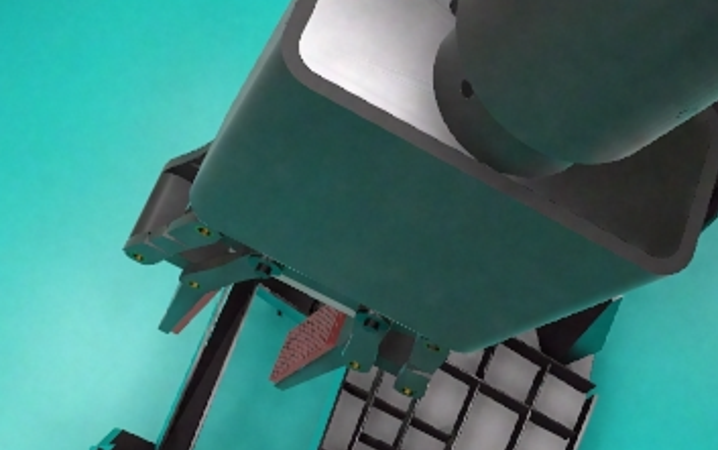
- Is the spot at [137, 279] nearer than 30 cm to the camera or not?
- No.
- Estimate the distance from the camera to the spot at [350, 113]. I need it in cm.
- About 22.8 cm.
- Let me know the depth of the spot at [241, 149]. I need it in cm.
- About 26.2 cm.
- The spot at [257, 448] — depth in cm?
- About 49.5 cm.
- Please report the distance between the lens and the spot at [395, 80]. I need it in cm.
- About 23.3 cm.
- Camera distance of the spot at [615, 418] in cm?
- About 51.3 cm.
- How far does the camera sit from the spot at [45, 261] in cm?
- About 51.5 cm.
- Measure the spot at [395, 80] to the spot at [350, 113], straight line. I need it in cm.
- About 1.2 cm.
